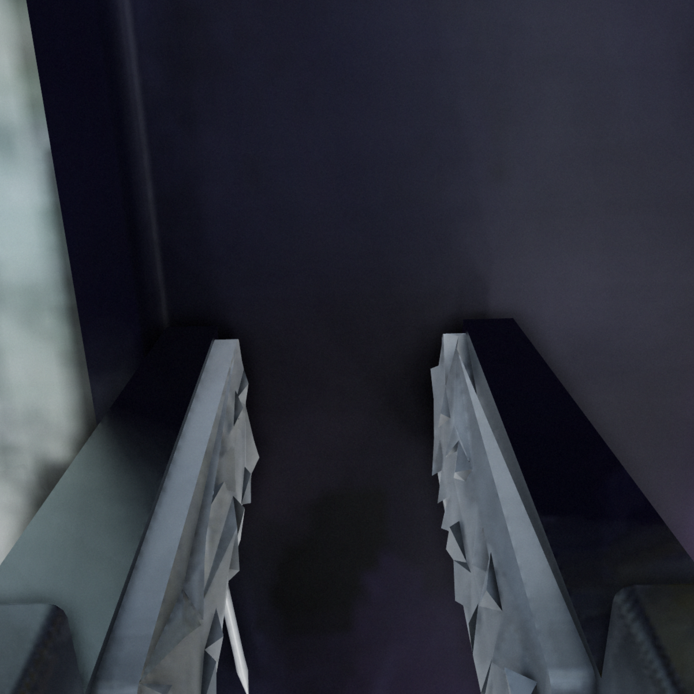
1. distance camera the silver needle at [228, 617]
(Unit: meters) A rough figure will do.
0.08
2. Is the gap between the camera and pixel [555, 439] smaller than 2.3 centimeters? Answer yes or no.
no
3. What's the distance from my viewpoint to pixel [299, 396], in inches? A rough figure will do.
3
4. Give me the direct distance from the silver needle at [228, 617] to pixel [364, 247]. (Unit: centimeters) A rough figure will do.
4
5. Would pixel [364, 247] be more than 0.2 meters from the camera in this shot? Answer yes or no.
no
